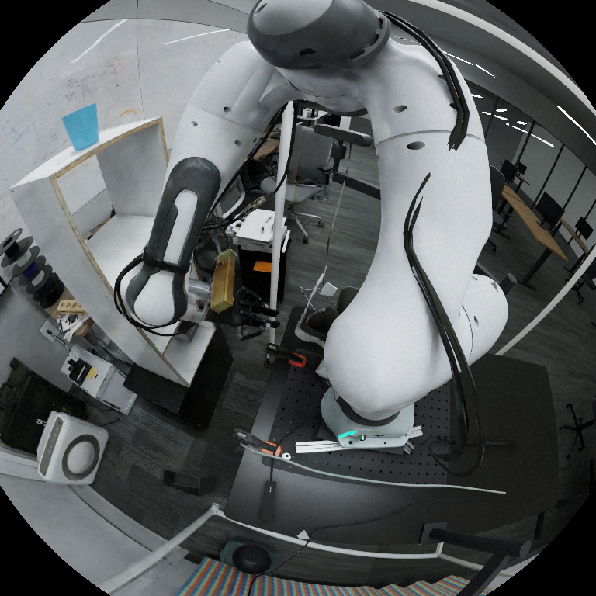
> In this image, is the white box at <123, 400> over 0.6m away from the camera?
Yes.
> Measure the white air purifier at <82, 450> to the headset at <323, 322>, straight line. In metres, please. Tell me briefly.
Somewhere around 1.470m.
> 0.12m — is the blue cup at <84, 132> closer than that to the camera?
No.
